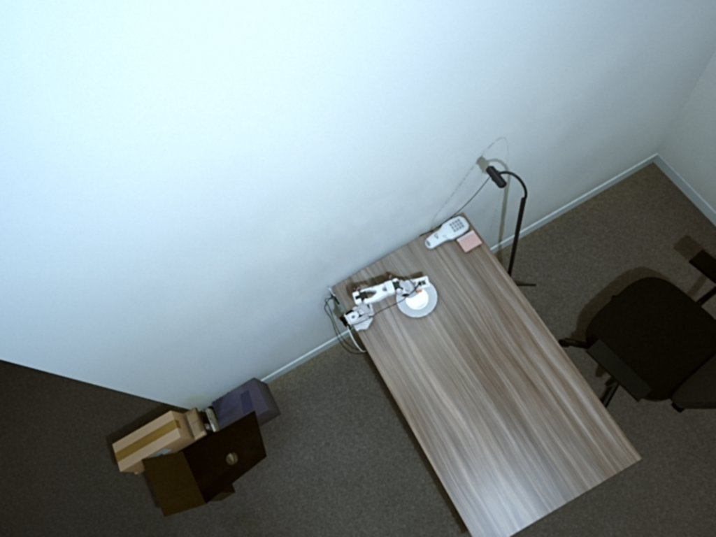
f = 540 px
> Which is closer to where the photo was taken from, pixel x=61, y=184 or pixel x=261, y=353?
A: pixel x=261, y=353
B: pixel x=61, y=184
B
> Next, the distance between the remote control at pixel x=458, y=227 and pixel x=424, y=228.
A: 0.04 m
B: 0.15 m
C: 0.10 m
D: 0.06 m
B
> If I'm looking through this camera, how far away is the remote control at pixel x=458, y=227?
A: 4.04 m
B: 11.54 m
C: 6.83 m
D: 2.39 m
D
> Which of the two, pixel x=633, y=115 or pixel x=308, y=409, is further from the camera?
A: pixel x=308, y=409
B: pixel x=633, y=115
A
